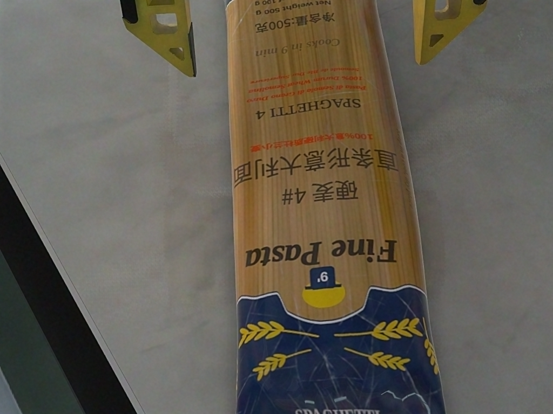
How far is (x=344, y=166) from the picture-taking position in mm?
493

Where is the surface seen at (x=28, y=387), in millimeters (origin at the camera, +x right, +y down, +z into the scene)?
(-287, 209, 1339)

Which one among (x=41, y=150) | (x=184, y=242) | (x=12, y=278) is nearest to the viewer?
(x=184, y=242)

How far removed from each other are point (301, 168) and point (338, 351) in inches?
3.76

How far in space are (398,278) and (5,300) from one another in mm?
1038

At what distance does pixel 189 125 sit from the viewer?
0.55m

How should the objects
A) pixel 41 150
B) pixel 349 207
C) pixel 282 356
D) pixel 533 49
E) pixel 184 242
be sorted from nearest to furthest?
pixel 282 356 < pixel 349 207 < pixel 184 242 < pixel 41 150 < pixel 533 49

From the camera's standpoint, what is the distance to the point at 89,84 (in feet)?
1.88

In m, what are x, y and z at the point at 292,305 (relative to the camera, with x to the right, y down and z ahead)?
(0.006, 0.038, 0.448)

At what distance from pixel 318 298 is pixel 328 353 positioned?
2.6 centimetres

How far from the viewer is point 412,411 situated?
16.59 inches

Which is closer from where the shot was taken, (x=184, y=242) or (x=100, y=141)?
(x=184, y=242)

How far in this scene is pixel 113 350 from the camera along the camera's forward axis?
0.47 m

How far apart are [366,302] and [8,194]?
0.27 meters

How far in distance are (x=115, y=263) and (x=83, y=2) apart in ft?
0.57

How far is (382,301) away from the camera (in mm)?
447

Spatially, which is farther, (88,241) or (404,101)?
(404,101)

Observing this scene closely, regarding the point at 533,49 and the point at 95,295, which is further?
the point at 533,49

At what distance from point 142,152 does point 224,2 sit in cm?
11.1

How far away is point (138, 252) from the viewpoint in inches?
19.91

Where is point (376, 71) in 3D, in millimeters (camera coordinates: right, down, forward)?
(46, -62, 532)

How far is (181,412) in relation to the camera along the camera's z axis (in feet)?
1.49

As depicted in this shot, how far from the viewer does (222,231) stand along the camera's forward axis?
512 millimetres
